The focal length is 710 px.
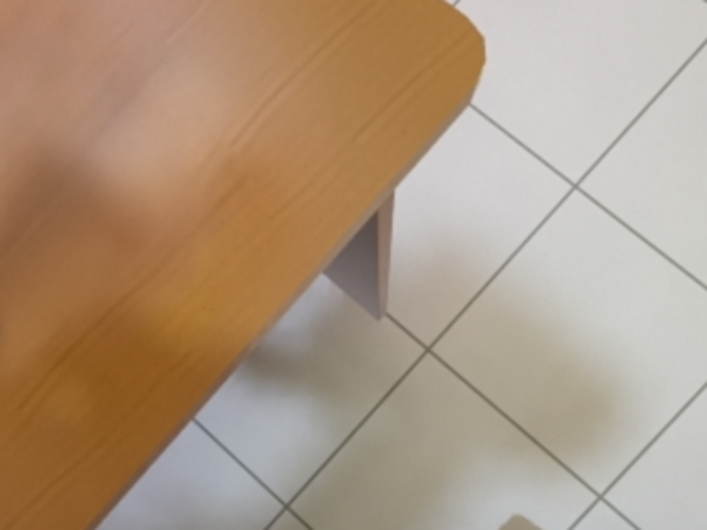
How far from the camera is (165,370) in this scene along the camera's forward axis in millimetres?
272

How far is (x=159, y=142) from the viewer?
11.46 inches

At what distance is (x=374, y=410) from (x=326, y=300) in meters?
0.172

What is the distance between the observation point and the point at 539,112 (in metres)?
1.069

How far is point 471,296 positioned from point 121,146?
77.7 centimetres

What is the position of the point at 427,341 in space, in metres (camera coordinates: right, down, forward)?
(0.097, 0.113, 1.008)

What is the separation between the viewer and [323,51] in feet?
0.971

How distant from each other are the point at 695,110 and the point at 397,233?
42.4 cm

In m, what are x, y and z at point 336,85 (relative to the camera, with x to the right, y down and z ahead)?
(-0.009, -0.068, 0.293)

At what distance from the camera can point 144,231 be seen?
0.284 meters

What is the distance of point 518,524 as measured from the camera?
3.126 ft

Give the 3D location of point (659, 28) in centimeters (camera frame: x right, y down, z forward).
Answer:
(40.6, -31.0, 108.6)

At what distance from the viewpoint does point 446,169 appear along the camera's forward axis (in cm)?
105.7

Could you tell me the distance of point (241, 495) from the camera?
3.184ft

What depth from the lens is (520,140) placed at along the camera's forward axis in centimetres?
106.2

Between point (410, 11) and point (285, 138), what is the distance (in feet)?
0.223

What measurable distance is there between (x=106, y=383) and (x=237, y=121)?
11.8 cm
